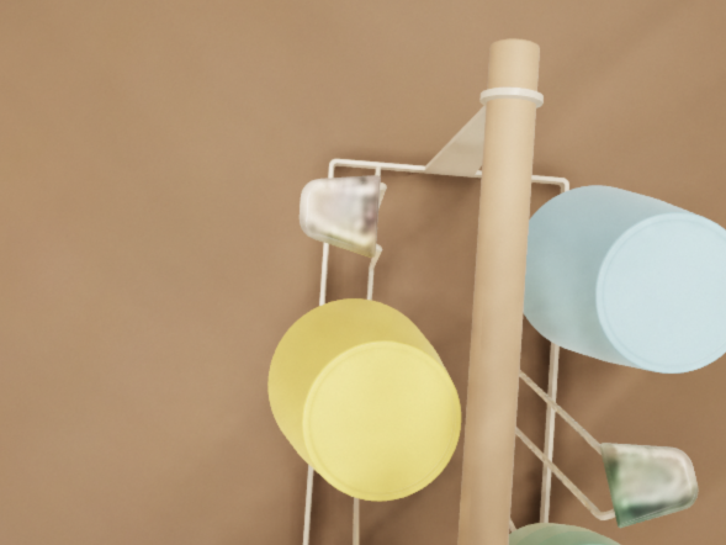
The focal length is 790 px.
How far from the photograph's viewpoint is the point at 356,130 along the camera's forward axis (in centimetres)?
41.7

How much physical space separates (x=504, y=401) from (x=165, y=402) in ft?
0.805

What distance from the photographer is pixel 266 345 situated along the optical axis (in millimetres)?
416

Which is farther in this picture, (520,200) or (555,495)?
(555,495)

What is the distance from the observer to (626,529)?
0.413 meters

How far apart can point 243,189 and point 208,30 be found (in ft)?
0.284

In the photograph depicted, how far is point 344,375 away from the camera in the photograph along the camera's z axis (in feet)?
0.840

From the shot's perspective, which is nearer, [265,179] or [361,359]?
[361,359]

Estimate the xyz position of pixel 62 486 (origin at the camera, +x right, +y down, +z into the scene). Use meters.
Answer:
(-0.158, 0.112, 0.415)

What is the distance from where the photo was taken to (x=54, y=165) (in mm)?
418

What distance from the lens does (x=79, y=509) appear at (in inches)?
16.35

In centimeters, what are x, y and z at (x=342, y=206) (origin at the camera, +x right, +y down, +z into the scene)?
(-0.7, -2.2, 26.6)

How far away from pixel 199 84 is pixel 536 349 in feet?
0.746

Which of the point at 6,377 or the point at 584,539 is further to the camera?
the point at 6,377

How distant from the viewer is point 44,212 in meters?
0.418

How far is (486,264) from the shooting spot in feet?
0.727

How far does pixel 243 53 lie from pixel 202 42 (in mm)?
22
